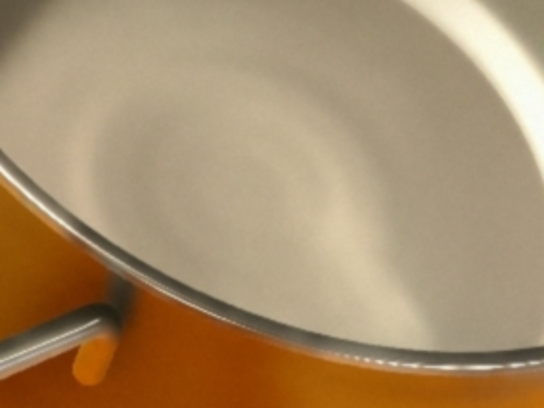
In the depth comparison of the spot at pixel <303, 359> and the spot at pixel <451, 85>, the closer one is the spot at pixel <303, 359>.
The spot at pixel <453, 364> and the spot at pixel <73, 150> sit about 95 mm from each other.
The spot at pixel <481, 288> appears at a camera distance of 384 mm.
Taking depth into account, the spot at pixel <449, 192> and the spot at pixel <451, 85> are 20 mm apart.
